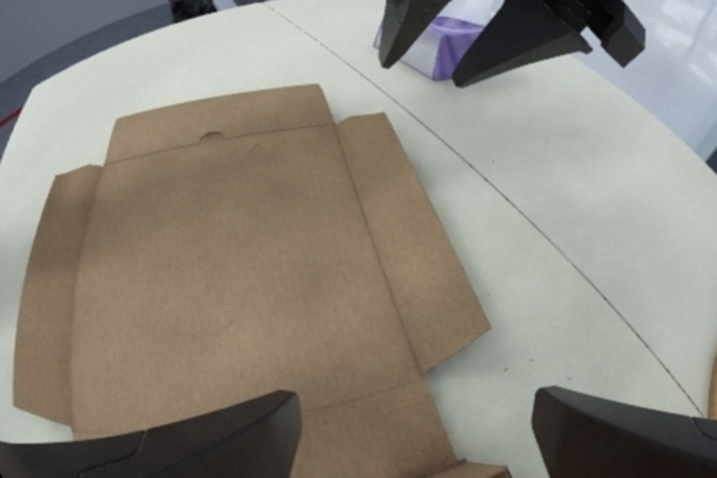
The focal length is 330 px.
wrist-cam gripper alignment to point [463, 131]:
1.8in right and 4.6in up
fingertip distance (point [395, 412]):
2.7in
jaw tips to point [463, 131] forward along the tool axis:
7.3in
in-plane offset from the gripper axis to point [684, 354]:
7.4in right and 1.9in down
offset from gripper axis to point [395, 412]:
0.3in left and 1.4in down
